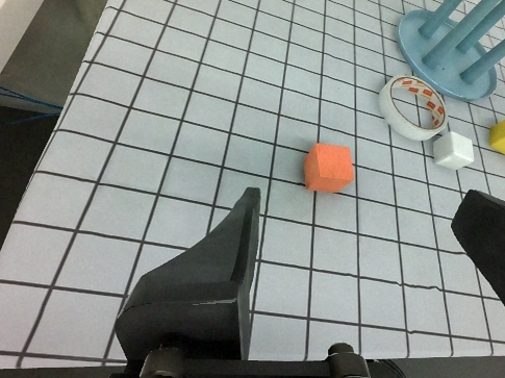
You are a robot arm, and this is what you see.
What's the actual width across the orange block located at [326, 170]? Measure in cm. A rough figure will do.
5 cm wide.
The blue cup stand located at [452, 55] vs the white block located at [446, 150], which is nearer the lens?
The white block, I think.
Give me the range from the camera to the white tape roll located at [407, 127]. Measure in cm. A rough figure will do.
33 cm.
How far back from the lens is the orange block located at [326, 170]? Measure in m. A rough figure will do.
The orange block located at [326, 170] sits about 0.25 m away.
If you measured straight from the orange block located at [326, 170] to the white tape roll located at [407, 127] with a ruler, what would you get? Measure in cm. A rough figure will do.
15 cm
